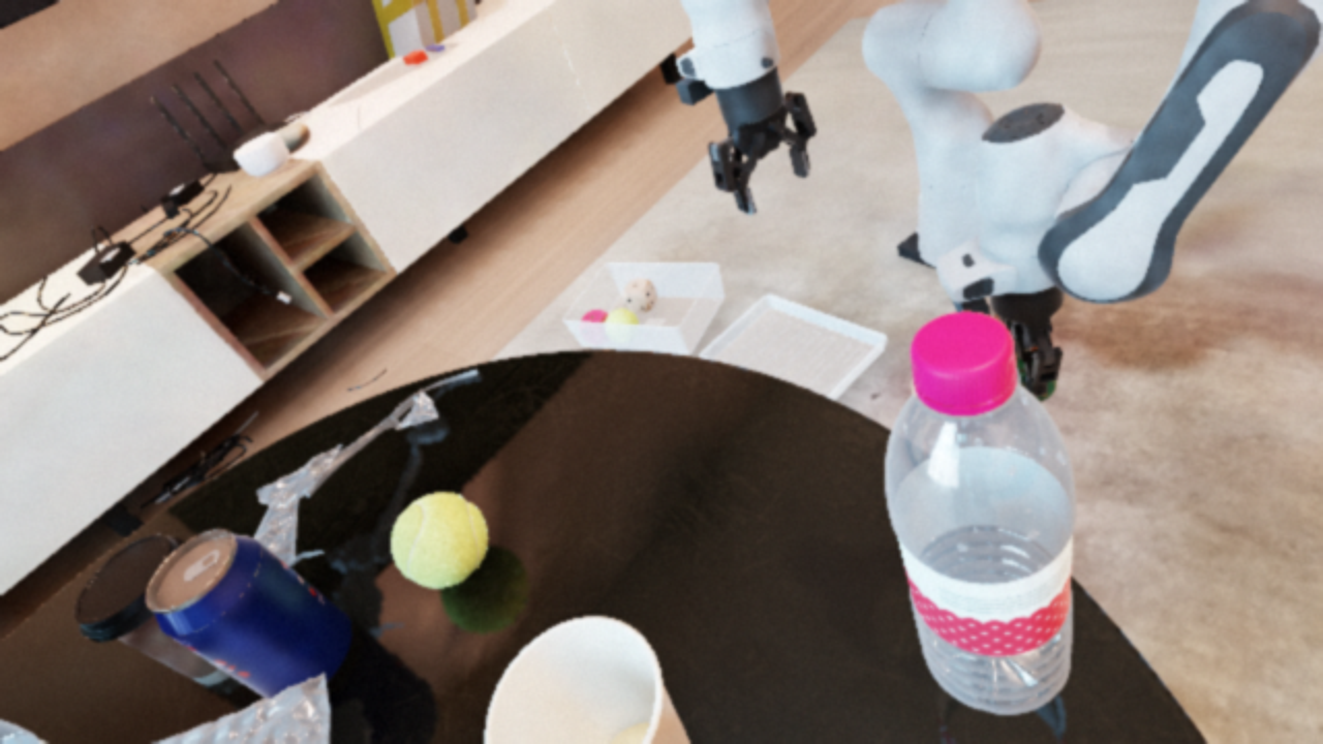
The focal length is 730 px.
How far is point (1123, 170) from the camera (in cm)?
56.5
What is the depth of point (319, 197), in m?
1.567
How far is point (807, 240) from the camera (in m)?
1.395
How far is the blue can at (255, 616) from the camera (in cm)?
44.2
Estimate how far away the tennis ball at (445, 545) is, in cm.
47.6
